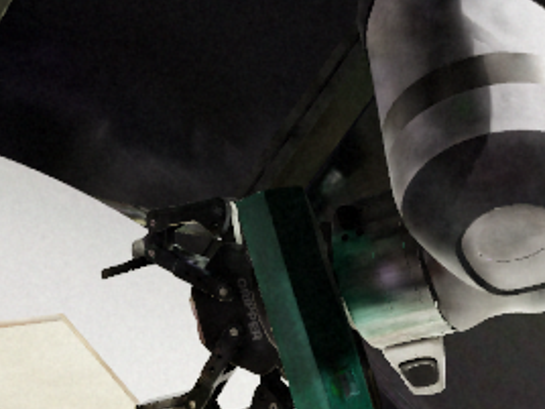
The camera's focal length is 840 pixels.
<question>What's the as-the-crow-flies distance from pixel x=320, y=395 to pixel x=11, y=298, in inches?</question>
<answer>19.8 inches</answer>
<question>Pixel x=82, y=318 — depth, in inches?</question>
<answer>35.1 inches</answer>
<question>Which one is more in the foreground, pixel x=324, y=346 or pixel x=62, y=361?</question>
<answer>pixel x=324, y=346</answer>
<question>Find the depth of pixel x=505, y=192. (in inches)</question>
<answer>14.1 inches</answer>
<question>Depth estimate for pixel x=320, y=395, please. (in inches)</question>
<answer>16.5 inches</answer>
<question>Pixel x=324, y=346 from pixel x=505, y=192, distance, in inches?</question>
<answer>5.0 inches</answer>
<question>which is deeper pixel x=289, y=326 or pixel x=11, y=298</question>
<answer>pixel x=11, y=298</answer>
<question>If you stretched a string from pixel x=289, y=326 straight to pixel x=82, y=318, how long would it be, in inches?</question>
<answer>20.3 inches</answer>
